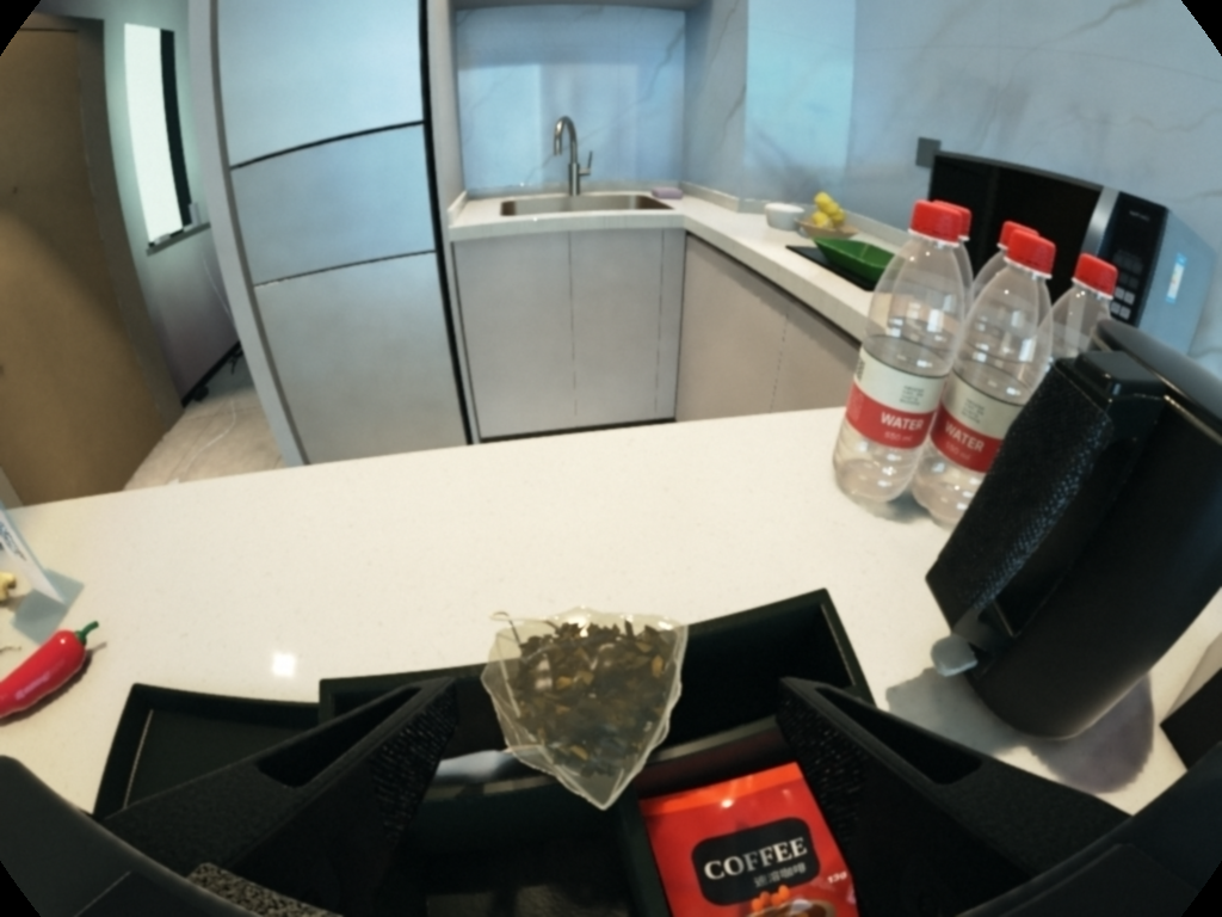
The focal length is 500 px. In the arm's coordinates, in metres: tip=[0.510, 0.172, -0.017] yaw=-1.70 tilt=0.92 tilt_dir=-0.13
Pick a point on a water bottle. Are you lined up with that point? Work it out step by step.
Water bottle: at (913, 313)
Going straight down, the gripper lands at: (617, 731)
Error right in the image ~ 0.169 m
Error up in the image ~ 0.198 m
Image right, in the arm's axes = (cos(yaw), sin(yaw)) = (cos(-1.70), sin(-1.70)) = (-0.129, -0.992)
Image up, in the arm's axes = (-sin(yaw), cos(yaw)) = (0.992, -0.129)
Move = error right * image right + error up * image up = 0.169 * (-0.129, -0.992) + 0.198 * (0.992, -0.129) = (0.175, -0.193) m
Goal = tip + move = (0.510, 0.172) + (0.175, -0.193) = (0.685, -0.021) m
Distance to move = sqrt(0.175**2 + (-0.193)**2) = 0.261 m
Lined up (within 0.02 m)? 0.261 >= 0.02, so no
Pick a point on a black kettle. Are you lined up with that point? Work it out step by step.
Black kettle: at (1140, 478)
Going straight down, the gripper lands at: (617, 731)
Error right in the image ~ 0.191 m
Error up in the image ~ 0.040 m
Image right, in the arm's axes = (cos(yaw), sin(yaw)) = (cos(-1.70), sin(-1.70)) = (-0.129, -0.992)
Image up, in the arm's axes = (-sin(yaw), cos(yaw)) = (0.992, -0.129)
Move = error right * image right + error up * image up = 0.191 * (-0.129, -0.992) + 0.040 * (0.992, -0.129) = (0.015, -0.195) m
Goal = tip + move = (0.510, 0.172) + (0.015, -0.195) = (0.525, -0.023) m
Distance to move = sqrt(0.015**2 + (-0.195)**2) = 0.196 m
Lined up (within 0.02 m)? 0.196 >= 0.02, so no
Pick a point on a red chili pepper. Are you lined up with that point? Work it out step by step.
Red chili pepper: at (73, 653)
Going straight down, the gripper lands at: (617, 731)
Error right in the image ~ -0.341 m
Error up in the image ~ 0.017 m
Image right, in the arm's axes = (cos(yaw), sin(yaw)) = (cos(-1.70), sin(-1.70)) = (-0.129, -0.992)
Image up, in the arm's axes = (-sin(yaw), cos(yaw)) = (0.992, -0.129)
Move = error right * image right + error up * image up = -0.341 * (-0.129, -0.992) + 0.017 * (0.992, -0.129) = (0.061, 0.336) m
Goal = tip + move = (0.510, 0.172) + (0.061, 0.336) = (0.571, 0.508) m
Distance to move = sqrt(0.061**2 + 0.336**2) = 0.341 m
Lined up (within 0.02 m)? 0.341 >= 0.02, so no
